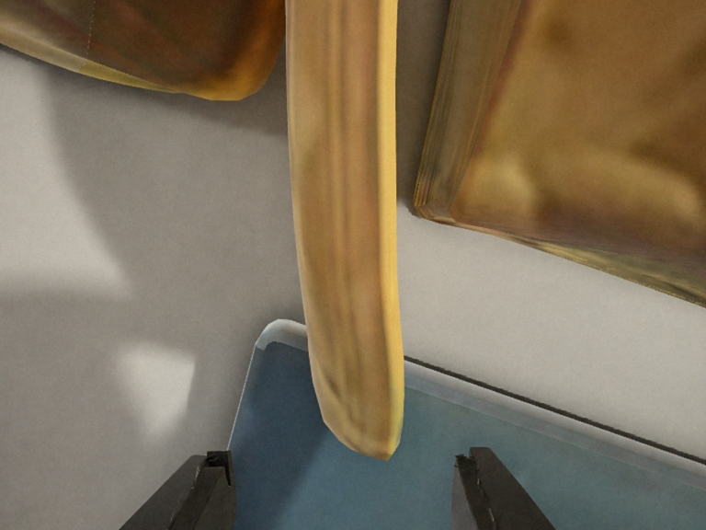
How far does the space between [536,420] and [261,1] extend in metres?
0.083

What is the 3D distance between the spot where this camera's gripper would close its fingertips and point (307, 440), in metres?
0.034

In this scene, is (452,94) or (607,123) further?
(452,94)

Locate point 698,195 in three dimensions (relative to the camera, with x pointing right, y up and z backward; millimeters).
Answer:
(40, 8, -83)

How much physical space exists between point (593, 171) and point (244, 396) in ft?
0.244

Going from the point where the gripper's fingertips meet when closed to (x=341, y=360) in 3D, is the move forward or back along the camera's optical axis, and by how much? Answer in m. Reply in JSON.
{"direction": "back", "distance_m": 0.024}

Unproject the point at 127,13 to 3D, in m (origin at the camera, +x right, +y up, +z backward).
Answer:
(-0.029, 0.033, -0.094)

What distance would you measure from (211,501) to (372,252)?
0.039m

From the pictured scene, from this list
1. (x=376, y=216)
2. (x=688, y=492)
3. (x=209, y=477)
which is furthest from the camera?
(x=688, y=492)

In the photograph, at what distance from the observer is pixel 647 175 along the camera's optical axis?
81 mm

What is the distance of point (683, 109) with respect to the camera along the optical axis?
0.243ft

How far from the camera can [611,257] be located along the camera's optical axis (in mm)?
137

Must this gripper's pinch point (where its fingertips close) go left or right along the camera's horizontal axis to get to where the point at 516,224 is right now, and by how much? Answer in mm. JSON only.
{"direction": "right", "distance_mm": 23}

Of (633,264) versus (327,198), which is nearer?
(327,198)

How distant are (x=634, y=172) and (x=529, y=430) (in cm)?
6.0

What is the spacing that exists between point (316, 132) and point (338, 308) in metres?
0.016

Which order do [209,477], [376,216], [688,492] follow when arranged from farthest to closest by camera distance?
[688,492] → [209,477] → [376,216]

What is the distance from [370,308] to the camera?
64 millimetres

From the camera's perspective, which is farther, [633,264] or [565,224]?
[633,264]

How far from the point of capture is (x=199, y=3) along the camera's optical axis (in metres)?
0.091

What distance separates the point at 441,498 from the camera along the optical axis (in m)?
0.129

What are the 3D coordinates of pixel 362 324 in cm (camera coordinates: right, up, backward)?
(0.1, -0.5, -6.6)

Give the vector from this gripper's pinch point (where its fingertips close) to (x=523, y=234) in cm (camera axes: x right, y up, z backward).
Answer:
(2.5, 3.4, -0.6)

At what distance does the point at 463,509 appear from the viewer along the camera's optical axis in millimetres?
81

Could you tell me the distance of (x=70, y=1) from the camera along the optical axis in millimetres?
94

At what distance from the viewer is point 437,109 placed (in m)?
0.136
